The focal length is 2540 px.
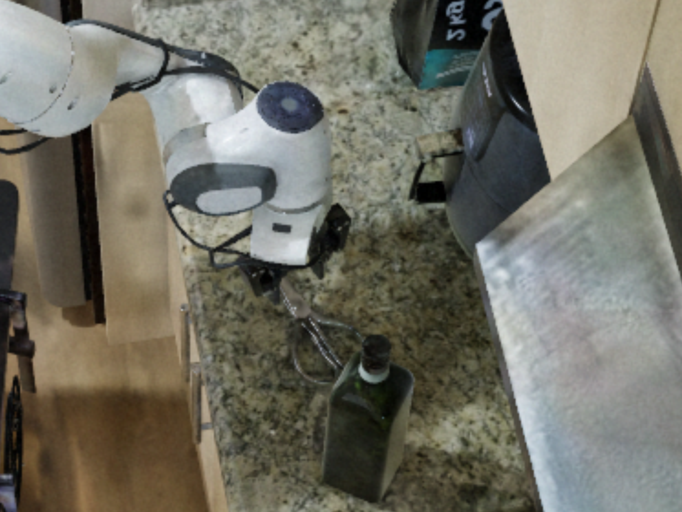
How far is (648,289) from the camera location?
6.678ft

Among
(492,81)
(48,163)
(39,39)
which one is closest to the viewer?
(39,39)

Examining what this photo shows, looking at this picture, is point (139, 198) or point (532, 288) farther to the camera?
point (139, 198)

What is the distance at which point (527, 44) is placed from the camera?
2.460 meters

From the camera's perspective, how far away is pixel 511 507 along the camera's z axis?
291.6cm

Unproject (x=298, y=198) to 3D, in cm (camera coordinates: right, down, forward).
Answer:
(-4.5, -6.2, 271.8)

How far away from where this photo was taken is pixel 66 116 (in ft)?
8.201

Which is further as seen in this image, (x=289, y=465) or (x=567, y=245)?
(x=289, y=465)

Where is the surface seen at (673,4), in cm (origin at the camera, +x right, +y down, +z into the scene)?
(25.4, -19.2, 193.9)

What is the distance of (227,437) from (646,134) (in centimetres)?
100.4

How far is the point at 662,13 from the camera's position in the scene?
1973 millimetres

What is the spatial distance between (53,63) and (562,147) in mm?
500

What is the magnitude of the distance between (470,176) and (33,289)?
1.311 metres

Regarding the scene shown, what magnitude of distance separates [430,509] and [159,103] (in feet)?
1.893

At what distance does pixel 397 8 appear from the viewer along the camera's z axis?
319.5cm

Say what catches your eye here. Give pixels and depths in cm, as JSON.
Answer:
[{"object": "dark glass oil bottle", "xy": [359, 399], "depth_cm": 271.7}]

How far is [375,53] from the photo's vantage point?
3.220 meters

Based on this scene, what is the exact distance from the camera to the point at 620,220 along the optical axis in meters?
2.069
